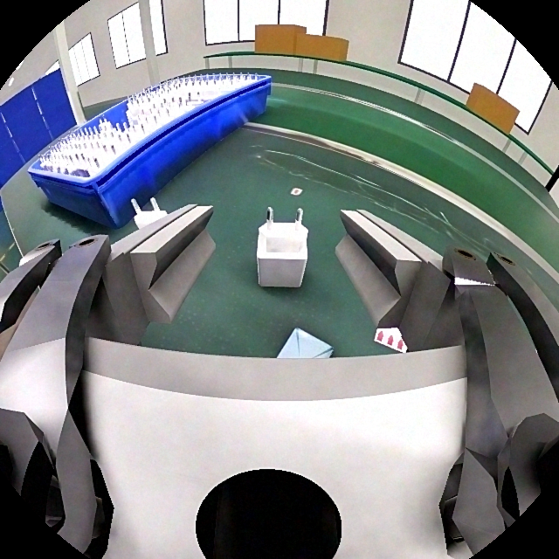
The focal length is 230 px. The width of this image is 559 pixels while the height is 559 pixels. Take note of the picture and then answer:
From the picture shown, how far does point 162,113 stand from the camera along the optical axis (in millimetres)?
262

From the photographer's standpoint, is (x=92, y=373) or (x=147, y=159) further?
(x=147, y=159)

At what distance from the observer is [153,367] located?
0.020m

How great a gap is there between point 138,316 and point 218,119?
1.259 feet

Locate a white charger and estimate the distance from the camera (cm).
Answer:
[282, 267], 17.9 cm

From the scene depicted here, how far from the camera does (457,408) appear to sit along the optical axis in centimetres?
1.5

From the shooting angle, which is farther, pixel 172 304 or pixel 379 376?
pixel 172 304

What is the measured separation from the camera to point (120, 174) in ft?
0.632

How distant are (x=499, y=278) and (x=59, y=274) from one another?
88mm

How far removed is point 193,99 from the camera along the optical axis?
35.3 centimetres

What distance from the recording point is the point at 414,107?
0.678 metres

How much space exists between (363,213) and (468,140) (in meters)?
0.984

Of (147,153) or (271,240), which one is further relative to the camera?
(147,153)

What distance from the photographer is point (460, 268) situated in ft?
0.113

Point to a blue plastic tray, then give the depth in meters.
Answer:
[61,178], 0.175 meters

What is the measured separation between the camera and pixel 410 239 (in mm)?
63

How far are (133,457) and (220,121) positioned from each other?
1.398 ft

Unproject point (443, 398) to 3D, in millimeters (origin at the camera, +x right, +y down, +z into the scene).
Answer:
(16, 12, 17)

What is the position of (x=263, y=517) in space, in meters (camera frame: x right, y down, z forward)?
(-0.001, 0.019, 0.011)
